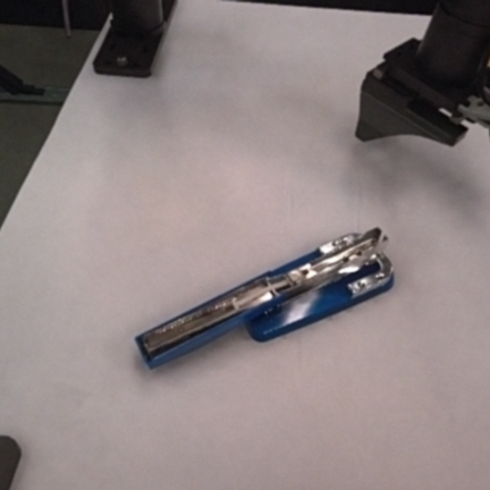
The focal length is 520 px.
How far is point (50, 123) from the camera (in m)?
1.56
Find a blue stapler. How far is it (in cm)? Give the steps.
Pixel: (302, 290)
Endpoints: (144, 360), (385, 255)
Apparent size = √((385 - 144)² + (360 - 255)²) = 263 px
Real size ≈ 21.2 cm
Distance from the camera = focal length · real size / apparent size = 520 · 21.2 / 263 = 41.9 cm
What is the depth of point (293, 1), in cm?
170.1
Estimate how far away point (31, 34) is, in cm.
187.1
